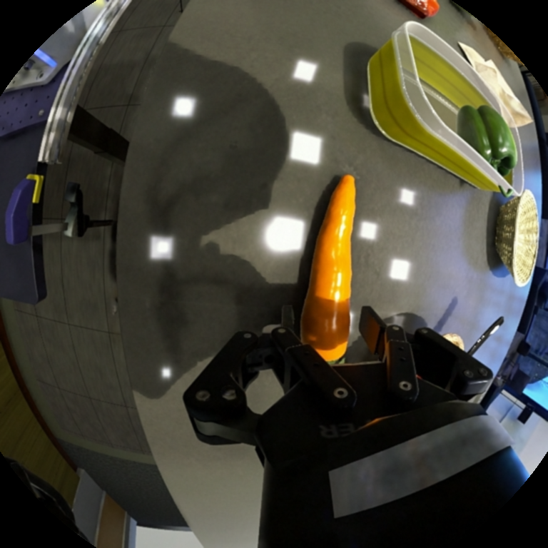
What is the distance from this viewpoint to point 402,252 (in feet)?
0.618

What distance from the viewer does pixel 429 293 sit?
21.3 centimetres

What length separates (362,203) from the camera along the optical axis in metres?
0.167

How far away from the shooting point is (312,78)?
131 mm

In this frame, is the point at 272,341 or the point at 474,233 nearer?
the point at 272,341

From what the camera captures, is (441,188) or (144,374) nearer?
(144,374)

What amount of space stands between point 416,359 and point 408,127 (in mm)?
161

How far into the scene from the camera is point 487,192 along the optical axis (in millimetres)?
209

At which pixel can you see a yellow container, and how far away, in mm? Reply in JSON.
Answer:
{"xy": [420, 103], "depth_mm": 92}

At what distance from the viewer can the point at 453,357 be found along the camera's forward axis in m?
0.083

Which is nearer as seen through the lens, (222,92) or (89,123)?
(222,92)

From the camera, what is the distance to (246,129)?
0.437 feet

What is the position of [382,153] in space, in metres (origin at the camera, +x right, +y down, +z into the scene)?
(0.093, -0.104, 0.160)

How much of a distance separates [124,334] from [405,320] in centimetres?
27.0

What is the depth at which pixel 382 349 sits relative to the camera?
122mm

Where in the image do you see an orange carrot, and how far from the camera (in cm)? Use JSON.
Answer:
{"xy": [332, 298], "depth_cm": 14.5}

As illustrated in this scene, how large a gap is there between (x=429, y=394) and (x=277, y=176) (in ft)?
0.505

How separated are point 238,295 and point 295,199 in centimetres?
8.0

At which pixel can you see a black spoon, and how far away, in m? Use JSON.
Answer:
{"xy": [476, 347], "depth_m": 0.180}

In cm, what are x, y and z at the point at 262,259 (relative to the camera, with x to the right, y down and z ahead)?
(-0.8, -1.0, 16.0)
